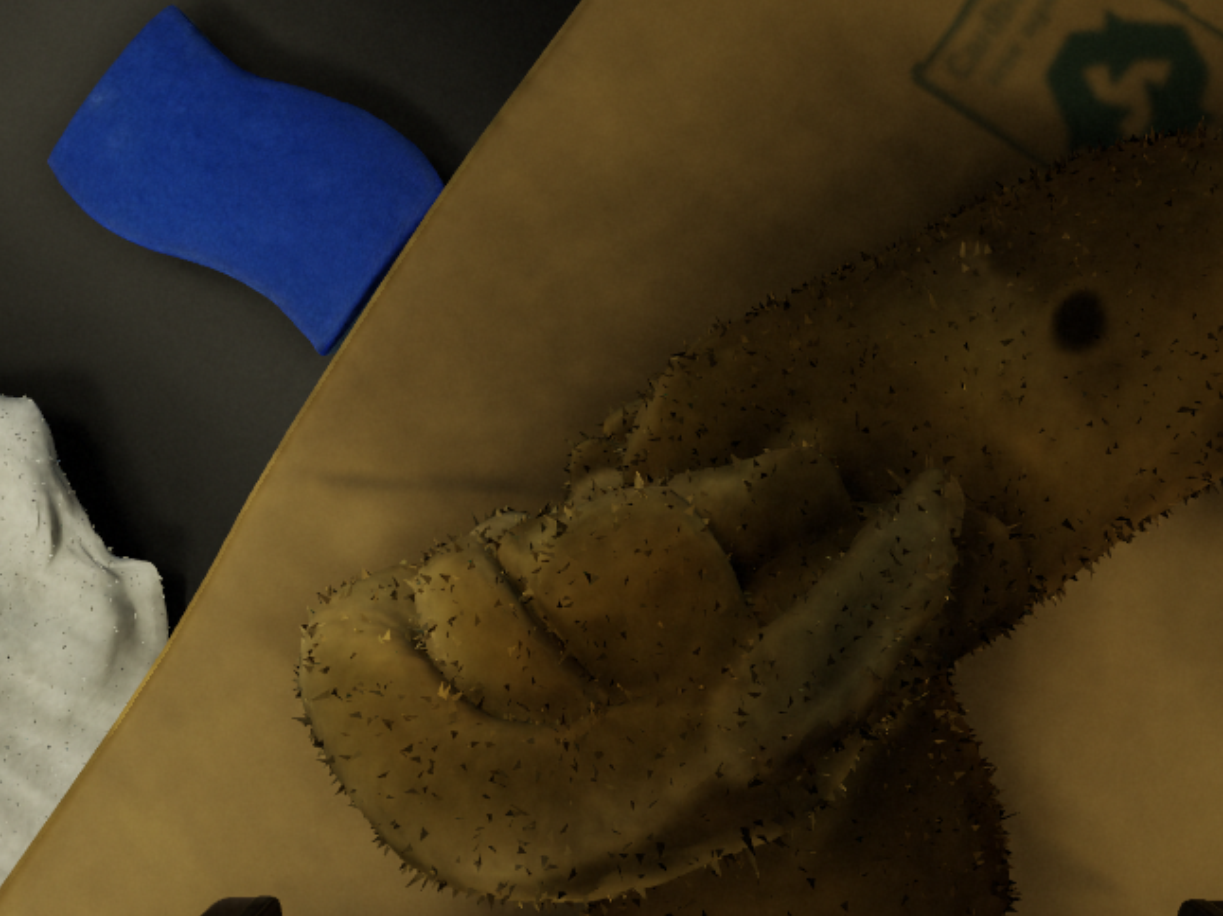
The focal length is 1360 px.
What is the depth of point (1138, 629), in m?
0.18
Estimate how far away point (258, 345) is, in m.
0.45
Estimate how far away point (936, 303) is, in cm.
14.0
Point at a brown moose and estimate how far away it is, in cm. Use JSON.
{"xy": [481, 716], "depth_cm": 12.9}
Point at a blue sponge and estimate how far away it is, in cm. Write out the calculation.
Location: (201, 167)
Edges: (193, 262), (297, 86)
Size in the image = sqrt((297 - 193)**2 + (262 - 86)**2) = 204 px
Physical size ~ 6.4 cm
Distance = focal length * physical size / size in the image = 1360 * 6.4 / 204 = 42.7 cm
